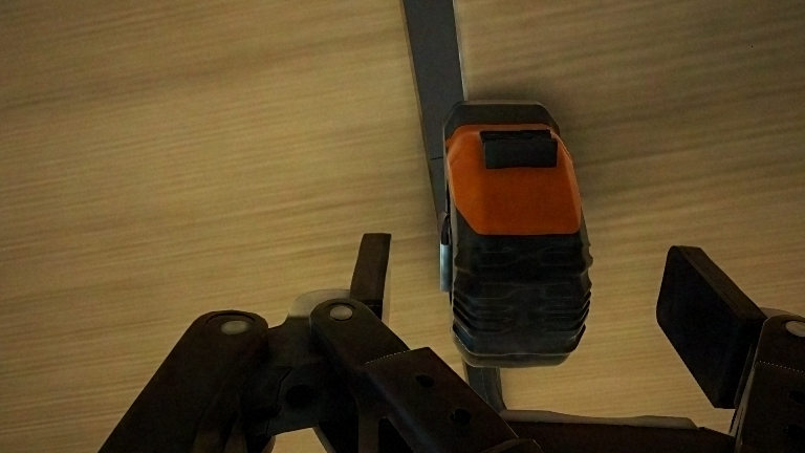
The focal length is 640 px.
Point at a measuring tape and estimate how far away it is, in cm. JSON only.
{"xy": [519, 305], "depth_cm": 15.8}
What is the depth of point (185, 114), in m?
0.211
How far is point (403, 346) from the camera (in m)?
0.107
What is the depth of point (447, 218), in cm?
19.5
